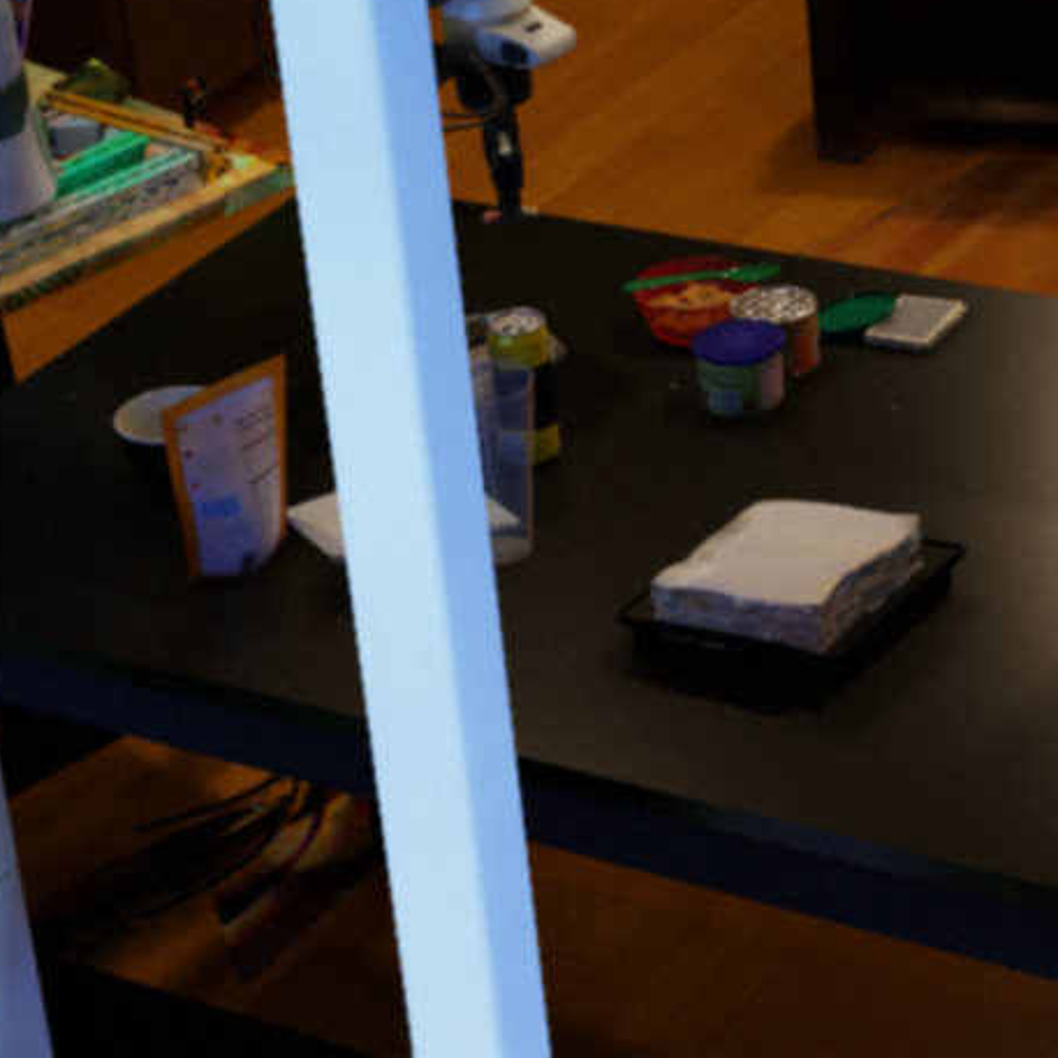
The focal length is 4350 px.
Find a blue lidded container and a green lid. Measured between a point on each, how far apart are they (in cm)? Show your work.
Blue lidded container: pixel (737, 387), depth ≈ 411.8 cm
Green lid: pixel (850, 311), depth ≈ 429.5 cm
Offset in the image plane ≈ 15.2 cm
Depth offset = 429.5 - 411.8 = 17.7 cm
Total distance = sqrt(offset in the image plane^2 + depth offset^2) = sqrt(15.2^2 + 17.7^2) = 23.3 cm
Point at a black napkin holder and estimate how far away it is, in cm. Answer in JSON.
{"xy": [873, 628], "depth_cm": 368.0}
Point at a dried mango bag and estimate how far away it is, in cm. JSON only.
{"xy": [225, 540], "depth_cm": 394.8}
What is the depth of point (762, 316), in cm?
418.8
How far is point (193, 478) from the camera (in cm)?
391.0
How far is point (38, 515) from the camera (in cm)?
413.2
